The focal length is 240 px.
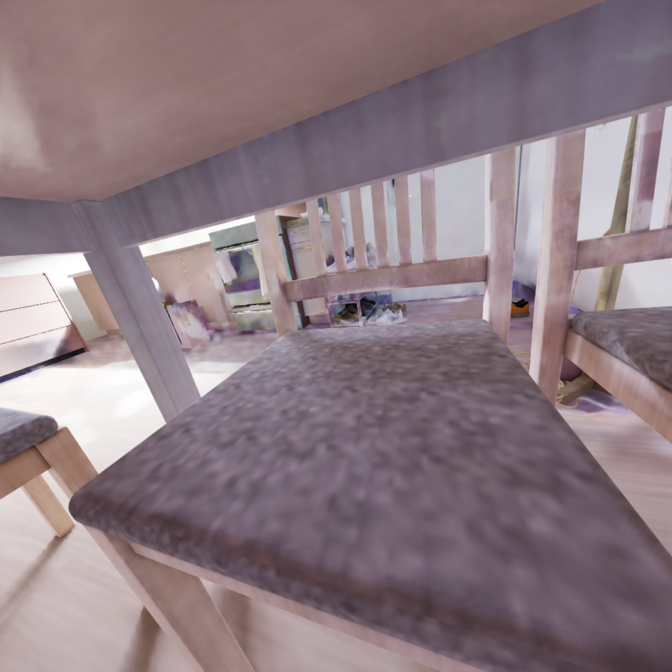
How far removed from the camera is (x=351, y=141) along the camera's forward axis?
24.2cm

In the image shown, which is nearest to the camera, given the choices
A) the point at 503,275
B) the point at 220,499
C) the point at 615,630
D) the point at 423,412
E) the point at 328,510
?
the point at 615,630

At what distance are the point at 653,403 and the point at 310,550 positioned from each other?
37.7 cm

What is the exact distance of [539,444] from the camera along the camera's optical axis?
0.576 feet

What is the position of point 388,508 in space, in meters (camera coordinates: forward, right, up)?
(0.152, 0.032, -0.107)

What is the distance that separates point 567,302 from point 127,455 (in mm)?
620

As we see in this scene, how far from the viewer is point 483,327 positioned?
0.389m

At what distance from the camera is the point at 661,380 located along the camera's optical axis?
249 mm

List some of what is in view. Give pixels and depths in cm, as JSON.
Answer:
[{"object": "chair", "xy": [455, 518], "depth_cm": 14.0}]

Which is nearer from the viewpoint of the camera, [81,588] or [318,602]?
[318,602]

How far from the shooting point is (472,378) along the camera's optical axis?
0.864ft

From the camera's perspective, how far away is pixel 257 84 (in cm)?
18.8

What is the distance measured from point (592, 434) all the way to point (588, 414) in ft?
0.322

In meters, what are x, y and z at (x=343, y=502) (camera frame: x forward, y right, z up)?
(0.160, 0.005, -0.109)

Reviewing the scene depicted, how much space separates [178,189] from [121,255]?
166mm

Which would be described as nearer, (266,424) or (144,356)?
(266,424)

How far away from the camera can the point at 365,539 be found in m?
0.138

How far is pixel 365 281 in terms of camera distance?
514 millimetres
